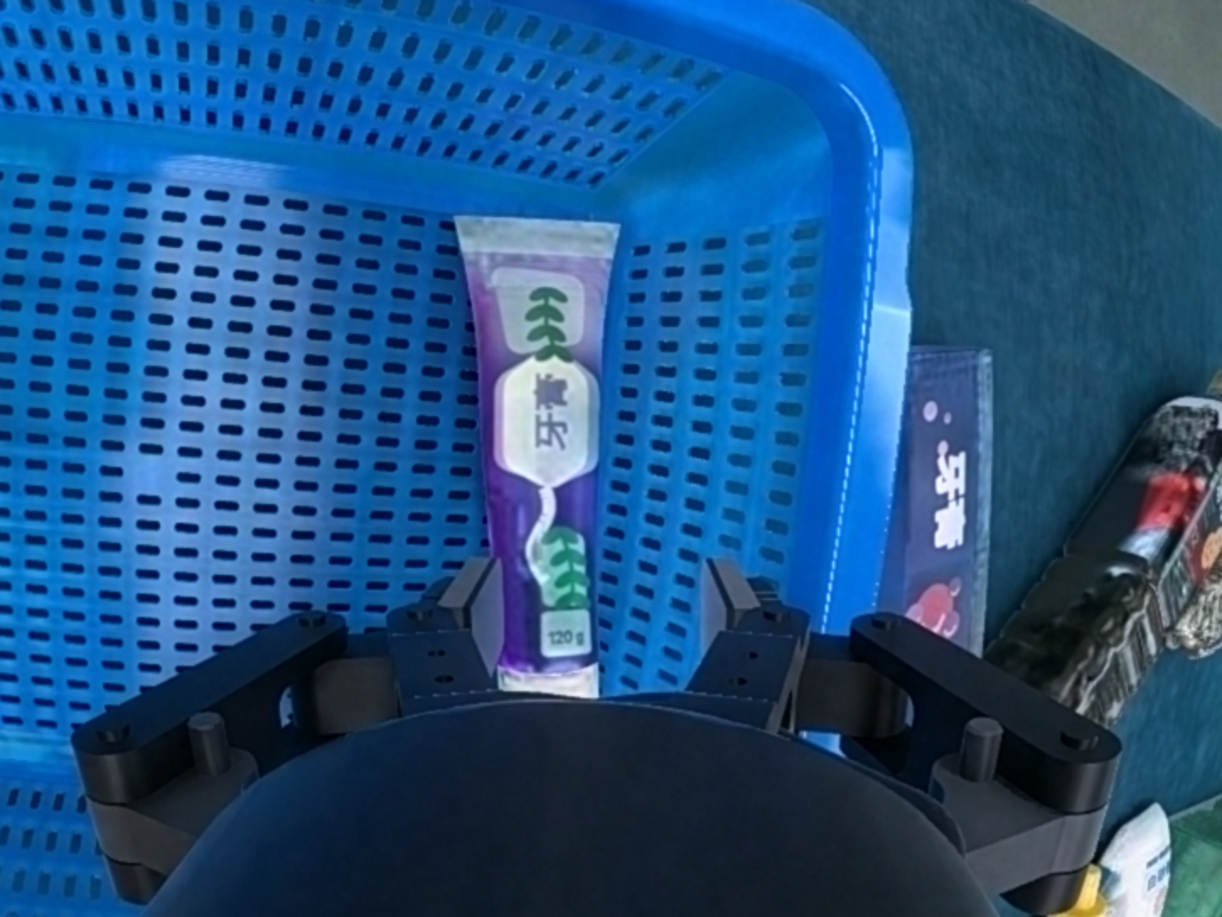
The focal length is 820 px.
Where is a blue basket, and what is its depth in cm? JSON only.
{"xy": [745, 162], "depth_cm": 21.1}
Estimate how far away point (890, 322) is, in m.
0.19
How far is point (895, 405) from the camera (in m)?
0.19
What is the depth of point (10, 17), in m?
0.14
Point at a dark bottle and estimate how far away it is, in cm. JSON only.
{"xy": [1195, 499], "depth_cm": 34.9}
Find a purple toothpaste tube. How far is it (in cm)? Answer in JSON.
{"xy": [550, 582], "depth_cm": 23.7}
